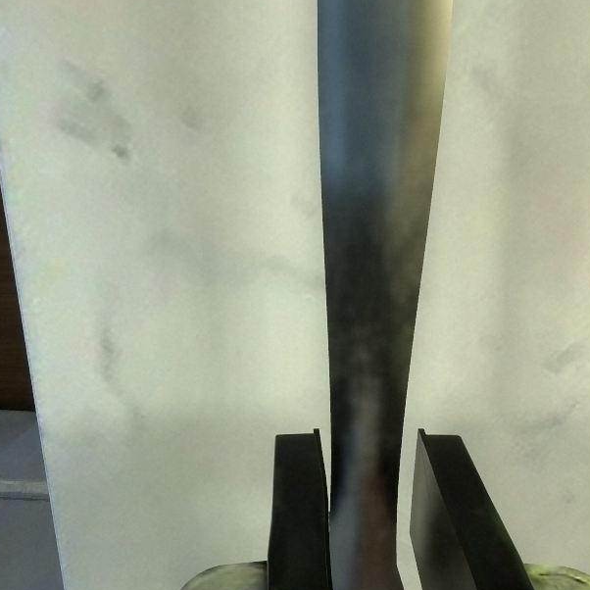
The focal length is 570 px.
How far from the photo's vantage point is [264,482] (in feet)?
0.463

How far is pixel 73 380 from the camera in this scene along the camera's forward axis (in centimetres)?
13.1

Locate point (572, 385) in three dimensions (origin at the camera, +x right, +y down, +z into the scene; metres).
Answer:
(0.065, 0.021, 0.134)

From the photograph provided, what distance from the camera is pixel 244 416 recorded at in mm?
135

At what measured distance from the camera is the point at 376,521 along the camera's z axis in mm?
100

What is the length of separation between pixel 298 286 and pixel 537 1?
7.1 centimetres

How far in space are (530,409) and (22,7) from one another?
136mm

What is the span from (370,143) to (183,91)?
49 mm

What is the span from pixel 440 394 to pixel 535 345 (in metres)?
0.024

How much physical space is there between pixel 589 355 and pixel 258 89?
3.70 inches

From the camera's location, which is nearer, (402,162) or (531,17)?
(402,162)

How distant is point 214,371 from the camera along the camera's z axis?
0.429ft

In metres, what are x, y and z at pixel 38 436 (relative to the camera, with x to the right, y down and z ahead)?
(-0.470, 0.260, 1.051)

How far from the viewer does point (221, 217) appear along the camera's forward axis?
0.119 m

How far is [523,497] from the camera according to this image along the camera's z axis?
145 millimetres

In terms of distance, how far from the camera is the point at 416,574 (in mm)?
152

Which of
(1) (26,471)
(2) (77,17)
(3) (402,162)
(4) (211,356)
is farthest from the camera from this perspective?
(1) (26,471)

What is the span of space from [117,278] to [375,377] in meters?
0.063

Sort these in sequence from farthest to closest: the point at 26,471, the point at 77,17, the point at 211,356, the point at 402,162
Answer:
the point at 26,471 > the point at 211,356 > the point at 77,17 > the point at 402,162

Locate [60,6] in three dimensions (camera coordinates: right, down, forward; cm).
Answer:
(-4.3, -5.3, 10.5)

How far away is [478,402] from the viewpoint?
0.135 meters

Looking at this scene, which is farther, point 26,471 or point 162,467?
point 26,471

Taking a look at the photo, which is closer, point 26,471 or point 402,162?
point 402,162
